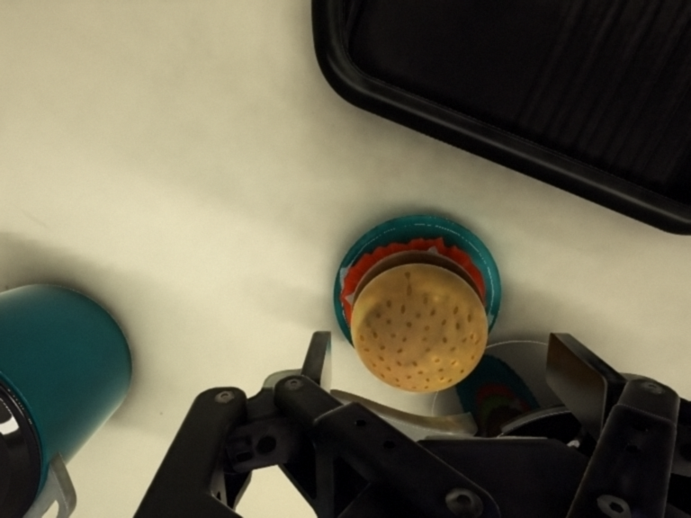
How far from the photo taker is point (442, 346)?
17.4 cm

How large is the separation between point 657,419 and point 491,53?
0.19 m

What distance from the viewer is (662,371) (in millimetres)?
250

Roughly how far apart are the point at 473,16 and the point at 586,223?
0.13 meters

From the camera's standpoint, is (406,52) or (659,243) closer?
(406,52)

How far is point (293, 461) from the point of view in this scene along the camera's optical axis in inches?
4.39

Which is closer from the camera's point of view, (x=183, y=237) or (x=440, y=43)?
(x=440, y=43)

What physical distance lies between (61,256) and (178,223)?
0.08m

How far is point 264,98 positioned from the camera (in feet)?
0.72

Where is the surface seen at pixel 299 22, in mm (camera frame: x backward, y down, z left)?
(-210, -127, 25)

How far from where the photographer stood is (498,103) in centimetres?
21.3

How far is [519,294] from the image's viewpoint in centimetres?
24.1

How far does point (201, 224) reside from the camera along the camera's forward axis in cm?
23.9

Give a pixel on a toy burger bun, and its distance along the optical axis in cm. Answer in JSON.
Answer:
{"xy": [422, 313], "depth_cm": 17.2}

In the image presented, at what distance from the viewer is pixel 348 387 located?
261 mm

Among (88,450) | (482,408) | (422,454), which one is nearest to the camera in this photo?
(422,454)

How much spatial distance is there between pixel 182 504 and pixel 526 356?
0.20m

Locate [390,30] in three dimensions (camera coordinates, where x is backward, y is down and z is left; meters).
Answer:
(-0.207, -0.122, -0.024)
